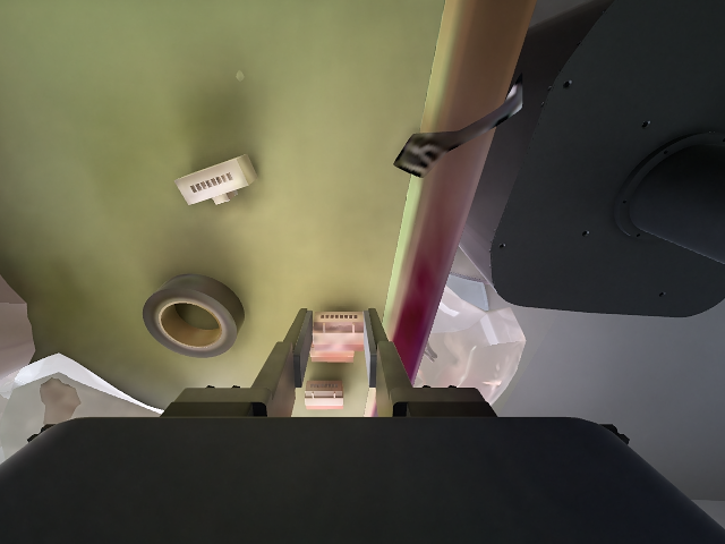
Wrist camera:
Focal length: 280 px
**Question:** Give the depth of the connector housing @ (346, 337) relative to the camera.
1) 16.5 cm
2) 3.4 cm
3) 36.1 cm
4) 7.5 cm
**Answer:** 1)

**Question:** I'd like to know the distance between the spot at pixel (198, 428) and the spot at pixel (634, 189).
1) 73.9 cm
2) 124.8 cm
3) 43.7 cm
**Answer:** 1)

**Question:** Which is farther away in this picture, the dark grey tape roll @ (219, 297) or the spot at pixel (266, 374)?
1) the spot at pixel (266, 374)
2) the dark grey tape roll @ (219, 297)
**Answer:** 2)

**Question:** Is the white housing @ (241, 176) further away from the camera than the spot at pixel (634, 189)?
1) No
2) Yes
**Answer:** 1)

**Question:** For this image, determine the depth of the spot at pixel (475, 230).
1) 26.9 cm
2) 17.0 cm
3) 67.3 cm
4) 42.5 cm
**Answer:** 3)

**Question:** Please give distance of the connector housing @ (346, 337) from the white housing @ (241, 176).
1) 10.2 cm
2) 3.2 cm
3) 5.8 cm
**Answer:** 1)

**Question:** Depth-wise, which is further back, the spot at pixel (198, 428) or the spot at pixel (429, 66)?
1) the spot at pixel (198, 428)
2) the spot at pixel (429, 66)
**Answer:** 2)

